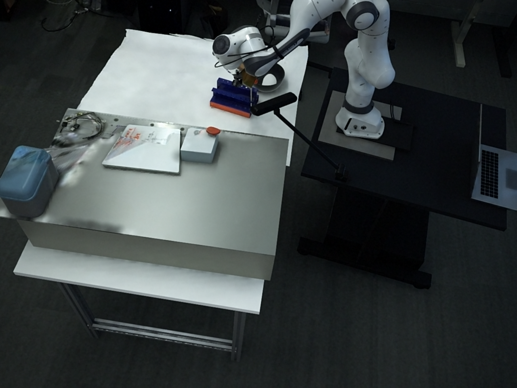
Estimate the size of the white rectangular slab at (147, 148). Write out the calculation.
Physical span ~ 23.9 cm
Edge pixels: (113, 145), (180, 152)
Span in the image = sqrt((180 - 113)**2 + (152 - 145)**2) = 67 px
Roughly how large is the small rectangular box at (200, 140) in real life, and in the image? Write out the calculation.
Physical span ~ 12.6 cm
Edge pixels: (195, 162), (203, 128)
Span in the image = sqrt((203 - 195)**2 + (162 - 128)**2) = 35 px
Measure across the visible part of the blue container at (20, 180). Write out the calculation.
Physical span ~ 23.0 cm
Edge pixels: (13, 214), (42, 149)
Span in the image = sqrt((42 - 13)**2 + (214 - 149)**2) = 71 px
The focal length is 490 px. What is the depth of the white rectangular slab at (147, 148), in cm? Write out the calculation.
Depth = focal length * physical span / span in the image = 490 * 23.9 / 67 = 174.8 cm
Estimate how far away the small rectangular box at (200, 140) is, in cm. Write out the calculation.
Depth = focal length * physical span / span in the image = 490 * 12.6 / 35 = 176.4 cm
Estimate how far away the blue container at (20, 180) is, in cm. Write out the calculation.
Depth = focal length * physical span / span in the image = 490 * 23.0 / 71 = 158.7 cm
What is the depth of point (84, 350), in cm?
241.8
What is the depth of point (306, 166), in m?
2.119
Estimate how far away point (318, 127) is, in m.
2.255
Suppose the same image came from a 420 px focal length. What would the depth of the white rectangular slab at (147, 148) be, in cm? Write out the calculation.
Depth = focal length * physical span / span in the image = 420 * 23.9 / 67 = 149.8 cm
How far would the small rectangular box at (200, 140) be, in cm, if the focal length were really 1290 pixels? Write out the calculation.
Depth = focal length * physical span / span in the image = 1290 * 12.6 / 35 = 464.4 cm
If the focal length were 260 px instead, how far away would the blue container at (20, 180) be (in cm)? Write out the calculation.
Depth = focal length * physical span / span in the image = 260 * 23.0 / 71 = 84.2 cm
